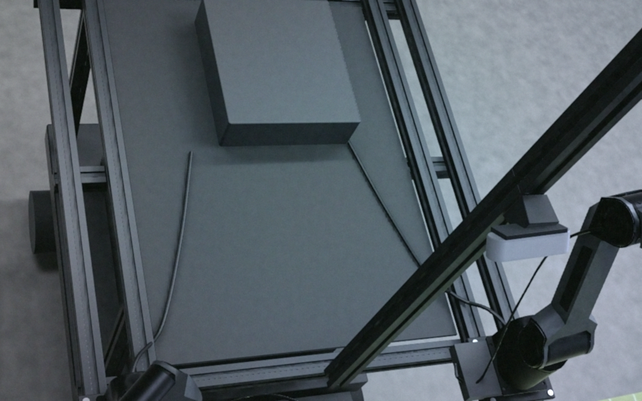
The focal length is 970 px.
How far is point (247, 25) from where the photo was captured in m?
1.631

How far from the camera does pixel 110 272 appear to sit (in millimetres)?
1930

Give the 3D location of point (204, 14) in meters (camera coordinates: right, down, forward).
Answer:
(-0.197, -0.314, 1.626)

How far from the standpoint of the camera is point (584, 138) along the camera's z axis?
880 millimetres

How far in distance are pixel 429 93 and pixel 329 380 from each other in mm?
597

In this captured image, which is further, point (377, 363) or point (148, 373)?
point (377, 363)

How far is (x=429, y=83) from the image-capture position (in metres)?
1.760

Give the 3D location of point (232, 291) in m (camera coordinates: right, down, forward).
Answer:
(-0.133, 0.138, 1.457)

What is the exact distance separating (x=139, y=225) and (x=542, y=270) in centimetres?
143.5

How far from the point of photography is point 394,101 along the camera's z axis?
1.737 metres

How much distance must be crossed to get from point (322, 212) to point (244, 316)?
0.236 m

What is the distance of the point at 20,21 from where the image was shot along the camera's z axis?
2.457 meters

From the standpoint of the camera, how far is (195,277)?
4.755 feet

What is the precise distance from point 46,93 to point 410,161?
1.102 m

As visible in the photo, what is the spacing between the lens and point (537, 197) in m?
0.956

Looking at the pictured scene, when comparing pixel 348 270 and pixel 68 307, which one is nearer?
pixel 348 270

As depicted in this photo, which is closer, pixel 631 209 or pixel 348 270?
pixel 631 209
